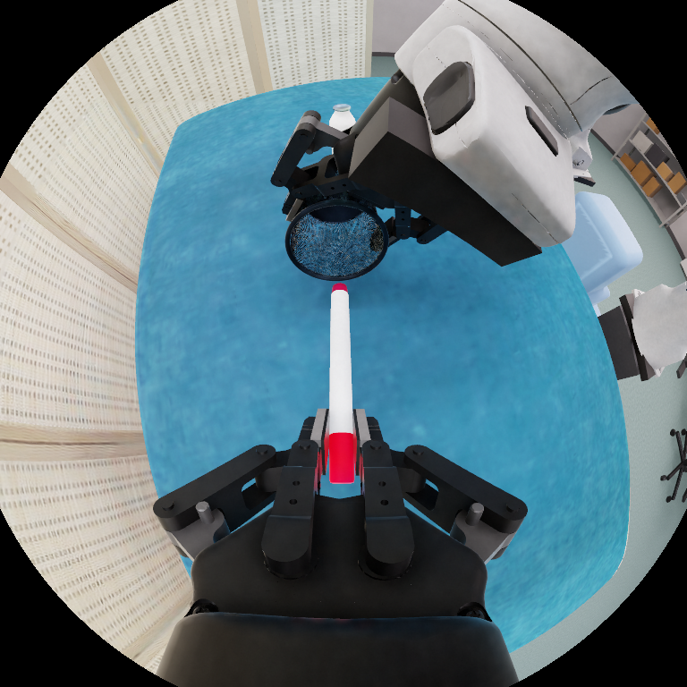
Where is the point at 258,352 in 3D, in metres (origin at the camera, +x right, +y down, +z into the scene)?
(-0.097, 0.011, 0.289)

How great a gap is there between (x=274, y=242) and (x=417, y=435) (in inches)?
11.76

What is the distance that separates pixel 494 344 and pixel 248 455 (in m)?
0.297

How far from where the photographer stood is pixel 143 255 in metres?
0.338

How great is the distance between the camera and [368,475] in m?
0.083

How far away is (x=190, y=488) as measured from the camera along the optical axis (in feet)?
0.242

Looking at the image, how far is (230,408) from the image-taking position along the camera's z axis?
0.896 feet

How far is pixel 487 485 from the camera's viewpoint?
0.252 ft

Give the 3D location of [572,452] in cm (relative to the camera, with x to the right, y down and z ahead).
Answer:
(31.6, 15.0, 24.3)

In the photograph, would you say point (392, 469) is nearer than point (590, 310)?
Yes

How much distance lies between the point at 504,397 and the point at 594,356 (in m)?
0.205

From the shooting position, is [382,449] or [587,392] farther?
[587,392]

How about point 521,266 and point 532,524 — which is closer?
point 532,524

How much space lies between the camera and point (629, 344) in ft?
0.940

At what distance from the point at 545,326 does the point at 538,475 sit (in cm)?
20.1

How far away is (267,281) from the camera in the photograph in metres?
0.313

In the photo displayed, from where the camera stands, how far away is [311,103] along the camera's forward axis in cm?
45.2

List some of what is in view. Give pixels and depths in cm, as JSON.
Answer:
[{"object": "black pen cup", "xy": [345, 209], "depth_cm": 28.1}]
